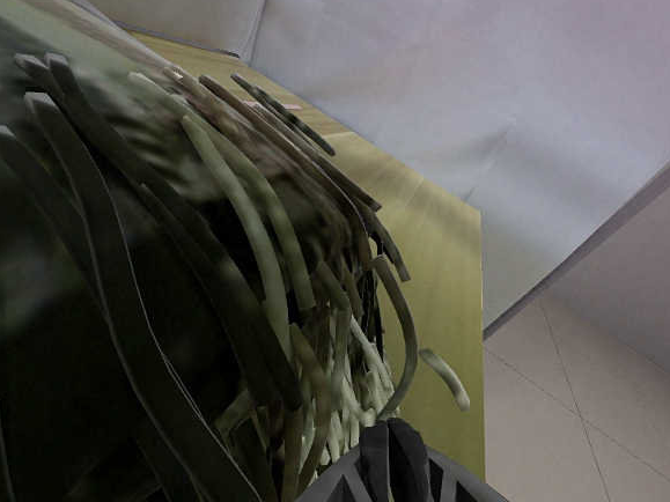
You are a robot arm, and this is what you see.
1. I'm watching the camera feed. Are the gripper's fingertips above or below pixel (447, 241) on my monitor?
In the frame, the gripper's fingertips are below pixel (447, 241).
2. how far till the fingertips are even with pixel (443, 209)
33.9 centimeters from the fingertips.
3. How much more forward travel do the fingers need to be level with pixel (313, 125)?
Still 35.3 centimeters.
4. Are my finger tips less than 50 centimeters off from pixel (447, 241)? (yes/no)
yes
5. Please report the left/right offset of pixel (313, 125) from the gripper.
Approximately 9.7 centimeters to the left.
